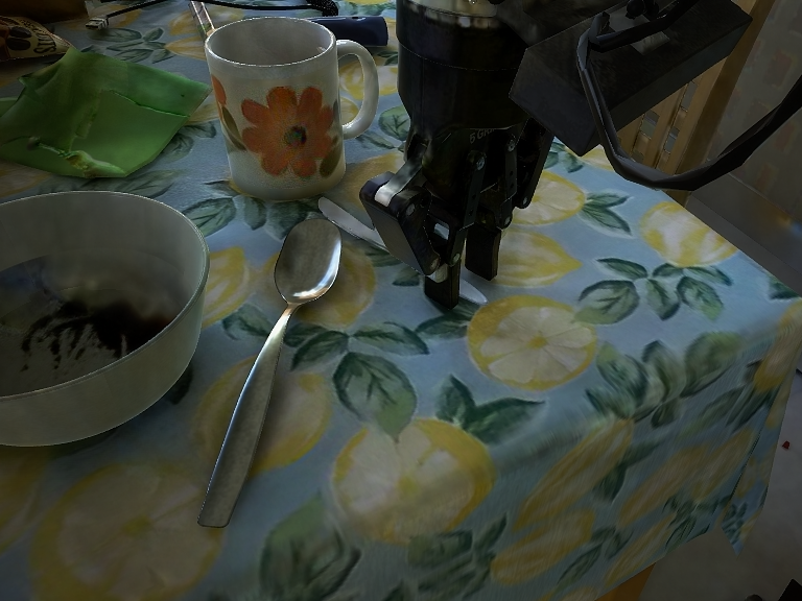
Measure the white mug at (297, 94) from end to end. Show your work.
True span ~ 12.5 cm
Opposite edges: (281, 16), (319, 194)
Apparent span = sqrt((319 - 281)**2 + (194 - 16)**2) = 182 px
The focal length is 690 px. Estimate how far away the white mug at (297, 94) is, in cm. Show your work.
Depth = focal length * true span / apparent span = 690 * 12.5 / 182 = 47.4 cm
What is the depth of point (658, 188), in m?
0.166
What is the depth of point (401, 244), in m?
0.349
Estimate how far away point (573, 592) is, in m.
0.534
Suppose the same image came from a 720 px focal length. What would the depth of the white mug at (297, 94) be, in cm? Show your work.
Depth = focal length * true span / apparent span = 720 * 12.5 / 182 = 49.5 cm
